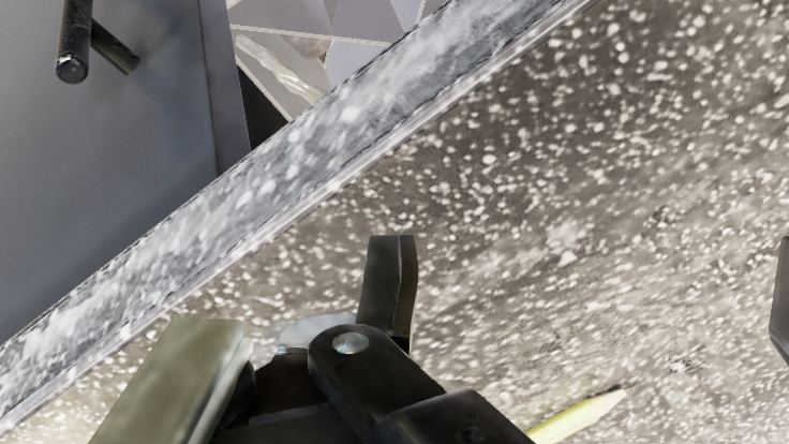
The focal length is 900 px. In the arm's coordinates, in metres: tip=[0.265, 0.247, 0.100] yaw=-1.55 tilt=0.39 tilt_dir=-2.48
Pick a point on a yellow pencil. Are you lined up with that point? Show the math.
Yellow pencil: at (556, 428)
Where the gripper would land: (498, 104)
Offset right in the picture ~ 0.026 m
Offset up in the picture ~ -0.127 m
Picture right, in the arm's axes = (cos(yaw), sin(yaw)) = (cos(-1.55), sin(-1.55)) = (0.021, -1.000)
Picture up, in the arm's axes = (-sin(yaw), cos(yaw)) = (1.000, 0.021)
Move = offset right * picture right + offset up * picture up = 0.026 * (0.021, -1.000) + (-0.127) * (1.000, 0.021) = (-0.126, -0.029) m
Target = tip + move = (0.265, 0.247) + (-0.126, -0.029) = (0.139, 0.218) m
Length of the move = sqrt((-0.126)**2 + (-0.029)**2) = 0.129 m
Lined up (within 0.02 m)? 0.129 >= 0.02, so no
